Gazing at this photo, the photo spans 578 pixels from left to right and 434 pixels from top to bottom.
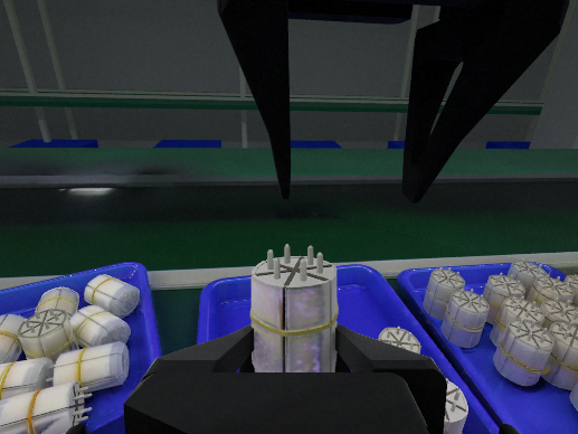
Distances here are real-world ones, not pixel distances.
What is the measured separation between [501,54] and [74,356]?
1.281ft

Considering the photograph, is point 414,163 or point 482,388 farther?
point 482,388

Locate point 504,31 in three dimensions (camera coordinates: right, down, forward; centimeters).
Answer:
(6.3, -5.4, 8.9)

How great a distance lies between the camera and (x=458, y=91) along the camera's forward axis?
4.19 inches

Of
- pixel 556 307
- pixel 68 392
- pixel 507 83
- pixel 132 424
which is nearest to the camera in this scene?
pixel 132 424

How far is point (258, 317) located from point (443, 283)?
12.93 inches

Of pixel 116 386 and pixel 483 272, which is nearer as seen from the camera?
pixel 116 386

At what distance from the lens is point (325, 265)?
0.15m

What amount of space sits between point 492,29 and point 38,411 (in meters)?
0.38

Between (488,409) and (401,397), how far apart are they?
287 mm

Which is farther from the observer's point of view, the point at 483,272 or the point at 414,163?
the point at 483,272

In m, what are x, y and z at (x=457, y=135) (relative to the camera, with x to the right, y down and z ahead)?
(0.062, -0.030, 0.114)

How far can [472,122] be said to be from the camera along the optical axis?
110mm

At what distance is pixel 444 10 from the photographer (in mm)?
120

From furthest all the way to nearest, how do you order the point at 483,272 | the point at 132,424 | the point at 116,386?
the point at 483,272 → the point at 116,386 → the point at 132,424

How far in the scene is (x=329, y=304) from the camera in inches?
5.26

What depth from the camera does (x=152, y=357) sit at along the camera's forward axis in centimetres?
33.1

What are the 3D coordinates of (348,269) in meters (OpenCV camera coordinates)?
(0.089, 0.077, 0.471)

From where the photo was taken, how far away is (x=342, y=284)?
0.47m

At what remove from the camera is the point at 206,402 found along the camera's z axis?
78 millimetres

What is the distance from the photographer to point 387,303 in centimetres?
42.0

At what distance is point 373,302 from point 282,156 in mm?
374

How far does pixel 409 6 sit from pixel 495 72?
5.1cm
